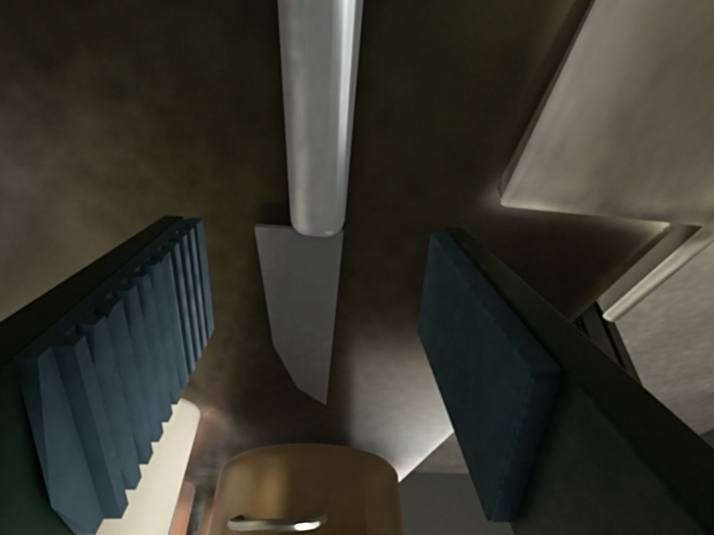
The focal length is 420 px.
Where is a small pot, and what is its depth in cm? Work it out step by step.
Position in the image: (318, 492)
Edges: (213, 505), (400, 505)
Size in pixels = 400 − 213 = 187 px
Actual size ≈ 17.6 cm
Distance = focal length × actual size ÷ size in pixels = 420 × 17.6 ÷ 187 = 39.5 cm
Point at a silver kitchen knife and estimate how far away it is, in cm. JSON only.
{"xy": [316, 74], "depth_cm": 10.6}
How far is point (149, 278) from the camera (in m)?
0.055
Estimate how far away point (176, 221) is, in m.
0.076
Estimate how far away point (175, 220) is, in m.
0.076
